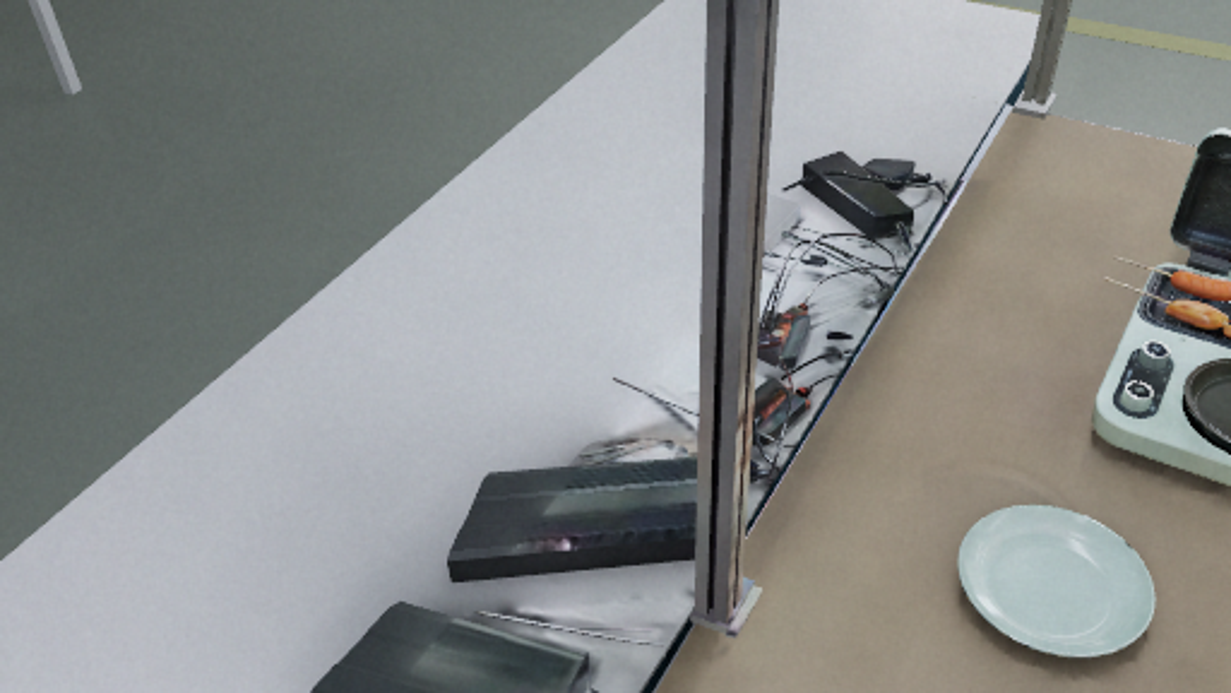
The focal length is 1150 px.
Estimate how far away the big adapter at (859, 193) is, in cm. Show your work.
Physical size ≈ 7.3 cm
Edges: (841, 218), (870, 180)
Size in the image = √((870 − 841)² + (218 − 180)²) = 48 px
Distance from the camera = focal length × physical size ÷ size in the image = 1150 × 7.3 ÷ 48 = 174.9 cm
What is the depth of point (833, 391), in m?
1.512
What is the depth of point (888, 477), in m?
1.368
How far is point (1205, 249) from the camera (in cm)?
154.6
